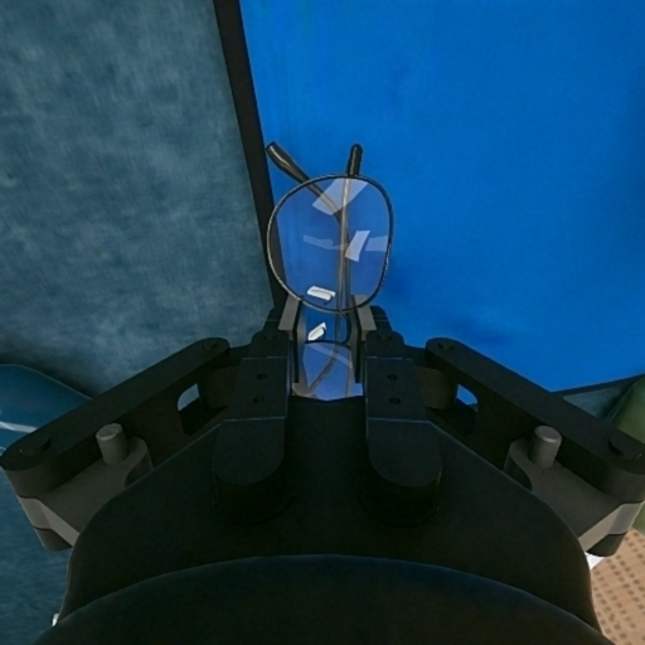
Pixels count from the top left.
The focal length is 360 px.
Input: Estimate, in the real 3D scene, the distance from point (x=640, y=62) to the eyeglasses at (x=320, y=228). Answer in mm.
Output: 157 millimeters
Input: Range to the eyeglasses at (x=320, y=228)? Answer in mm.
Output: 130 millimeters
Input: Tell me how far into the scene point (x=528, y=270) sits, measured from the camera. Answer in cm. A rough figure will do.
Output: 21 centimeters
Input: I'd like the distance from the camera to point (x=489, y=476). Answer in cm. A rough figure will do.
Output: 7 centimeters
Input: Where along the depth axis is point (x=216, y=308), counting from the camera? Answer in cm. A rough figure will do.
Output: 19 centimeters
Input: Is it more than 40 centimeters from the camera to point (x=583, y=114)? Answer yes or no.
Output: No
